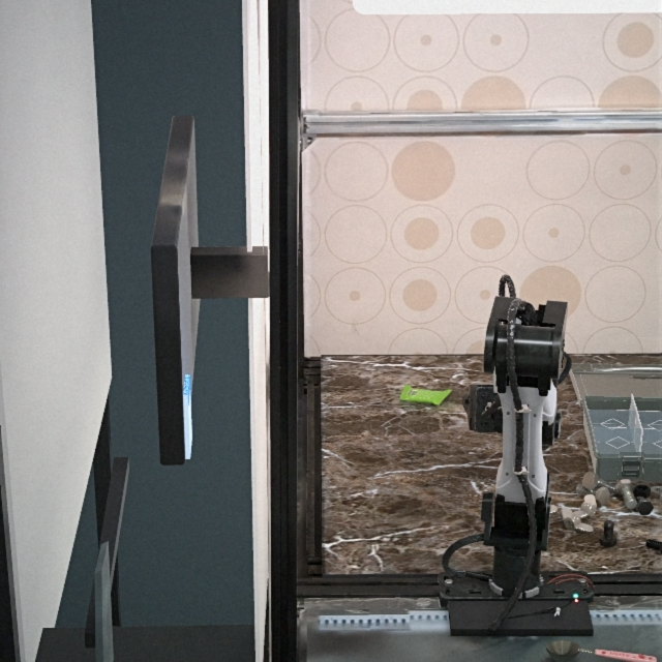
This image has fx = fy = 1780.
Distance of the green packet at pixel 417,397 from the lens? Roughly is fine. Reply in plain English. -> Maybe 287 cm.
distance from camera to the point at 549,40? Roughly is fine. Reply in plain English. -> Depth: 286 cm.
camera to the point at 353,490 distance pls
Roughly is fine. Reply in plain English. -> 261 cm or so.
